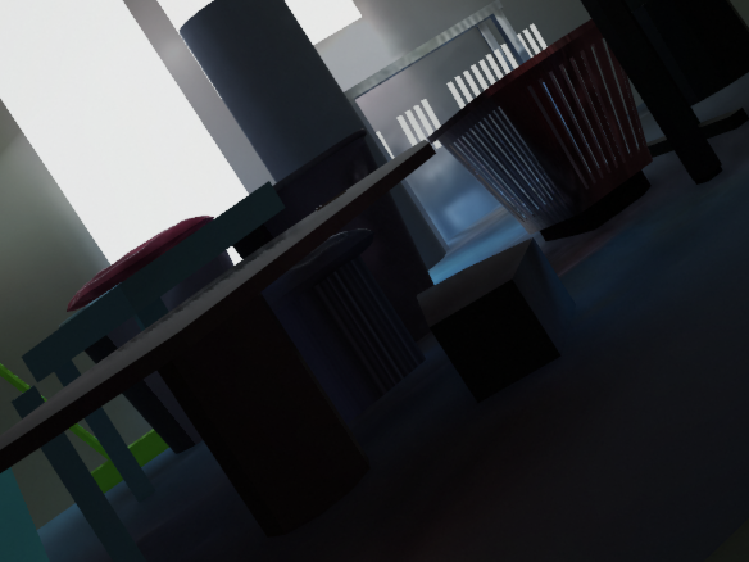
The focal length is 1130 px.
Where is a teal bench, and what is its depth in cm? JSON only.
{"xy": [80, 332], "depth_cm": 168.8}
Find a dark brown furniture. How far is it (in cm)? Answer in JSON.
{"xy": [269, 467], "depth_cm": 149.9}
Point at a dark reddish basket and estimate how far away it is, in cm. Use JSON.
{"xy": [522, 86], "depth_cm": 211.3}
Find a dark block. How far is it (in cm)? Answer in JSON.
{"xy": [499, 298], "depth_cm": 152.2}
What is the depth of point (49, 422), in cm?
113.7
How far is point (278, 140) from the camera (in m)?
3.067
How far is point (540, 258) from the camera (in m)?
1.702
